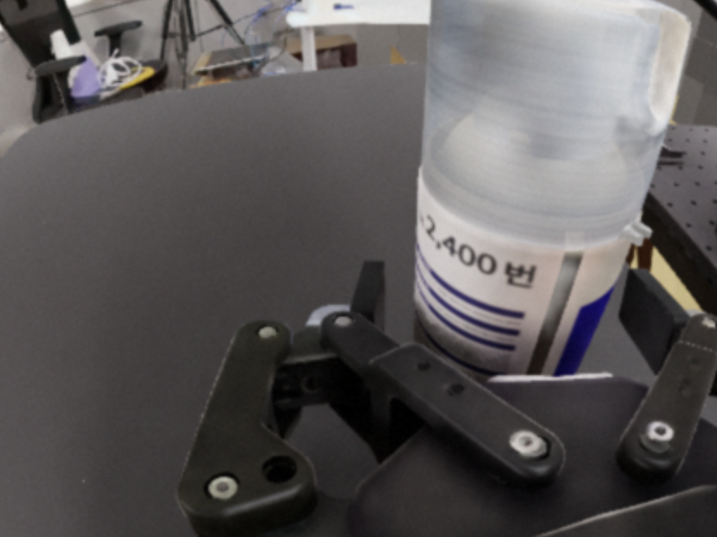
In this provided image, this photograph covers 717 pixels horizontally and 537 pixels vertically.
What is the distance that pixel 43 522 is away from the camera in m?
0.19

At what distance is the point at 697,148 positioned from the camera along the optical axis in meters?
0.41

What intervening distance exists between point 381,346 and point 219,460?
0.147 ft

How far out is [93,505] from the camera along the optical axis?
0.672ft

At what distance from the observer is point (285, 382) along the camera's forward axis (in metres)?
0.11

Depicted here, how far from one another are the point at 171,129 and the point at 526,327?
0.54 metres

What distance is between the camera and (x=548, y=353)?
11.6 centimetres

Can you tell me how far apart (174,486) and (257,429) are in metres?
0.18

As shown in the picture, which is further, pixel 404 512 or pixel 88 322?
pixel 88 322

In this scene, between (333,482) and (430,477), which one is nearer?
(430,477)

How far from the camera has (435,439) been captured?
3.17 inches

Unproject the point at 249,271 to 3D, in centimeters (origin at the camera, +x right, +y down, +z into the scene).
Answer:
(-8.0, 0.2, 33.5)

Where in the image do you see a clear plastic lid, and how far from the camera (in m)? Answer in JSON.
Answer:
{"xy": [574, 73], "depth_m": 0.068}

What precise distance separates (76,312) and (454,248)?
315 mm

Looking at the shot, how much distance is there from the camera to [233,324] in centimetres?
29.8

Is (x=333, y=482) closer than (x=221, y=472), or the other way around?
(x=221, y=472)

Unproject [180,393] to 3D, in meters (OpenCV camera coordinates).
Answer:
(-0.107, 0.073, 0.259)

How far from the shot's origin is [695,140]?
16.87 inches
